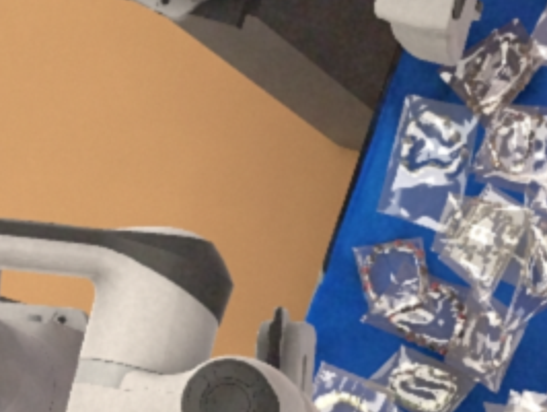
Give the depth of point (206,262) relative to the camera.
Maybe 10.0 feet.
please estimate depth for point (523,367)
Roughly 11.5 feet from the viewpoint.
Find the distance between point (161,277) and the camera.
It's about 9.9 feet away.
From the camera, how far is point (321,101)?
Maybe 13.3 feet.
